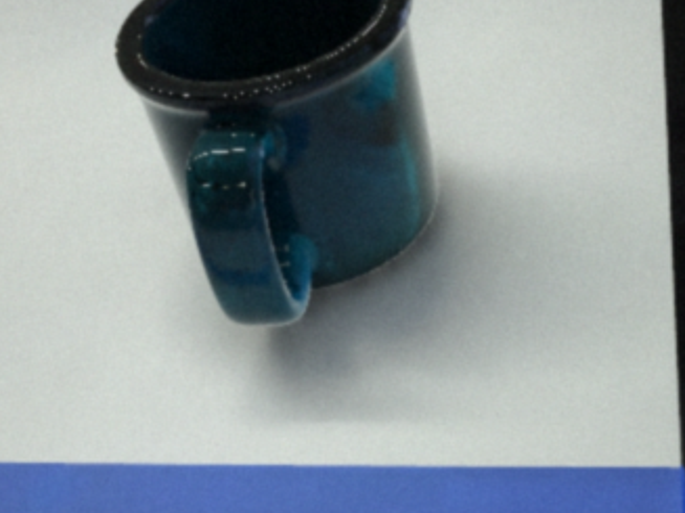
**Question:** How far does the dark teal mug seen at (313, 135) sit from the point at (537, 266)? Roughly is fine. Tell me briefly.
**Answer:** roughly 9 centimeters

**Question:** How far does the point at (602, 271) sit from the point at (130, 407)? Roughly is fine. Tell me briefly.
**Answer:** roughly 17 centimeters

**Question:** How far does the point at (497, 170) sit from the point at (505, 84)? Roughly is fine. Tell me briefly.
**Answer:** roughly 6 centimeters

